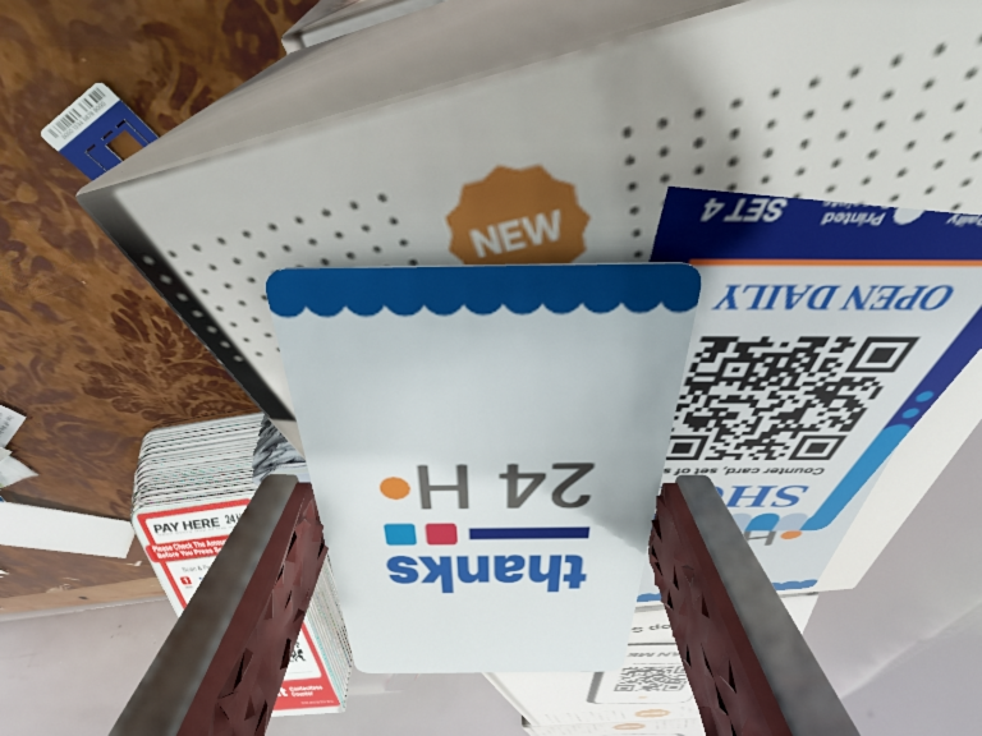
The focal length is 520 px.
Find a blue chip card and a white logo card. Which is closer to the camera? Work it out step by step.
Blue chip card: pixel (83, 113), depth ≈ 22.1 cm
White logo card: pixel (458, 437), depth ≈ 7.6 cm
Depths: 7.6 < 22.1
Closer to the camera: white logo card
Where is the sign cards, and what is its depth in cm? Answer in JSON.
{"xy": [246, 470], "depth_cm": 35.7}
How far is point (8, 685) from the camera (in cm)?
58.4
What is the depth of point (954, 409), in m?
0.09
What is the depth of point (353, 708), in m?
0.47
